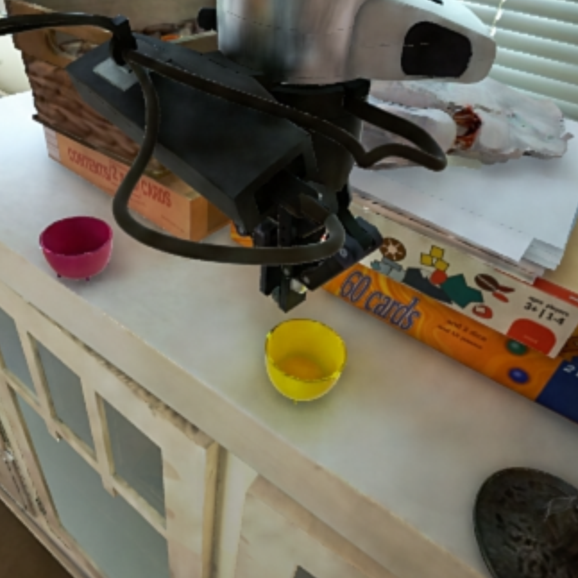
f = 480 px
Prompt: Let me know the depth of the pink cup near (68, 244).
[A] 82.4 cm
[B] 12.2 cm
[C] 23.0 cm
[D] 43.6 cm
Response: D

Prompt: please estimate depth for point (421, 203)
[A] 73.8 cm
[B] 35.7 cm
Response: B

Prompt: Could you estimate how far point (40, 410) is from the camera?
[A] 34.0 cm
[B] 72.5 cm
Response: B

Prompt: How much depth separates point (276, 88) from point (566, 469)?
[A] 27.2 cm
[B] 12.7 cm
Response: B

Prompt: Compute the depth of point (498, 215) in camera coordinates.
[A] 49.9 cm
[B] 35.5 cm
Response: B

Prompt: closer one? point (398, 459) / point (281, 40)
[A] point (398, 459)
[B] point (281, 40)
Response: B

